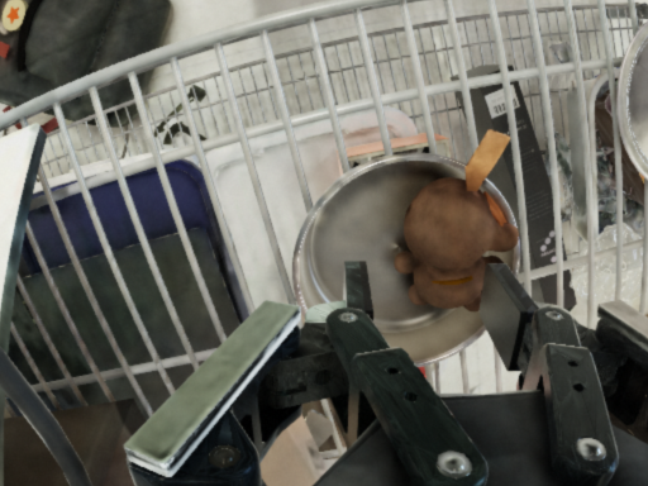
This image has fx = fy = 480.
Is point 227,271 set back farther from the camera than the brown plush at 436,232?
Yep
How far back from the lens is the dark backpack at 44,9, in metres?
~0.632 metres
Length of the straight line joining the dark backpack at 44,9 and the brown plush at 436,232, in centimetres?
~76.7 centimetres
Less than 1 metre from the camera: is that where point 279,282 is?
Yep
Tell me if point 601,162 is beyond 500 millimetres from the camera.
Yep
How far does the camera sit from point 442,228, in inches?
~7.3 inches
